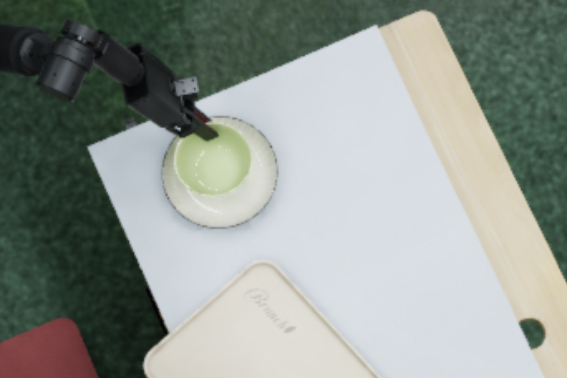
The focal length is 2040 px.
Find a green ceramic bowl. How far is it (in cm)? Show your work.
Position in the image: (227, 163)
Opposite edges: (181, 182), (247, 140)
Size in pixels = sqrt((247 - 181)^2 + (182 - 140)^2) = 78 px
Physical size: about 12.1 cm
Distance = focal length * physical size / size in pixels = 2040 * 12.1 / 78 = 316.5 cm
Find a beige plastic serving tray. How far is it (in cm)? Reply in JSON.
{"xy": [216, 372], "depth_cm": 315.7}
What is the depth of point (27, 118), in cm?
391.8
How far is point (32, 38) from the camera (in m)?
2.942
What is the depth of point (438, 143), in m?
3.247
